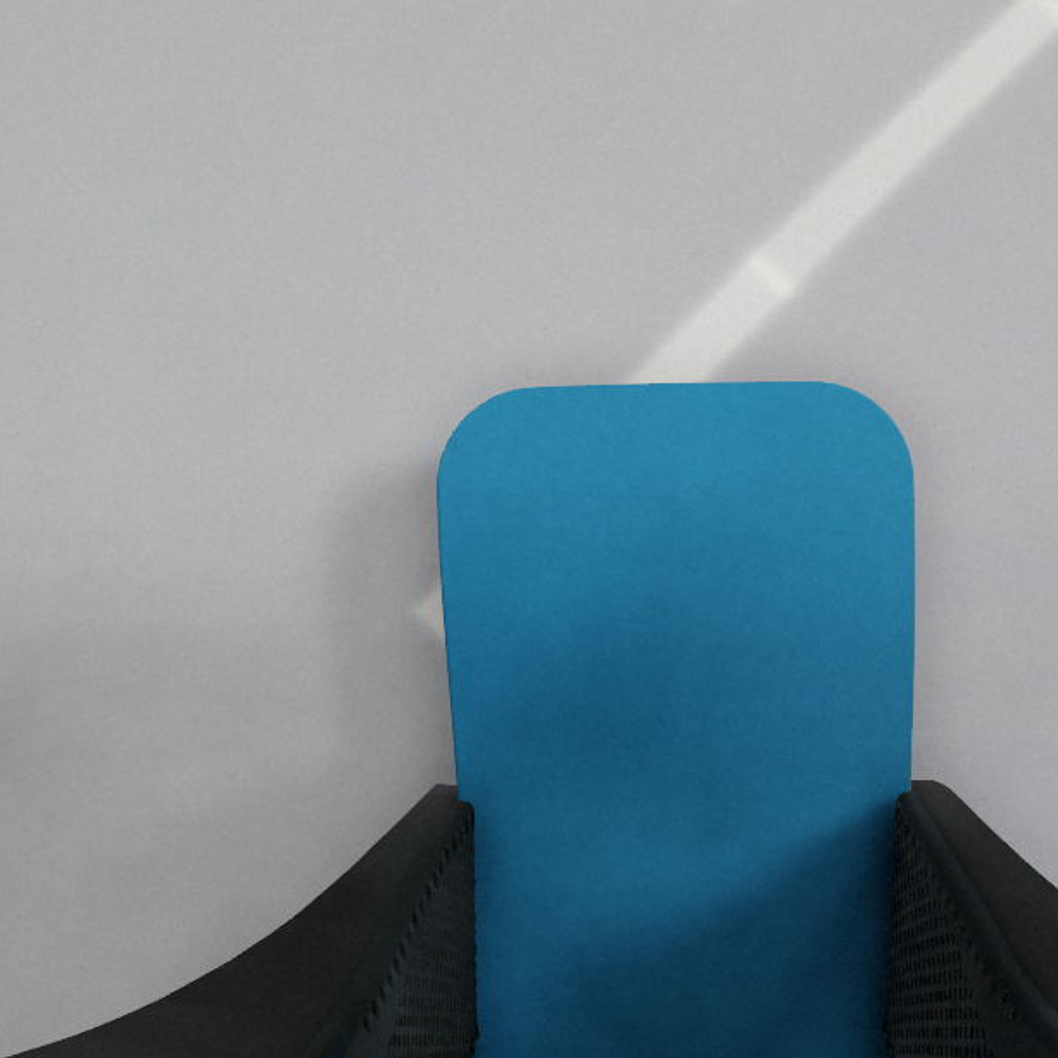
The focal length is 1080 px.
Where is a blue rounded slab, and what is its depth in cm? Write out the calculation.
Location: (734, 667)
Edges: (474, 845), (894, 845)
Apparent size = 894 - 474 = 420 px
Physical size ~ 4.4 cm
Depth = focal length * physical size / apparent size = 1080 * 4.4 / 420 = 11.3 cm
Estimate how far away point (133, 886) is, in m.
0.144
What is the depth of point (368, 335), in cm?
14.0
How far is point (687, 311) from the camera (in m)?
0.139
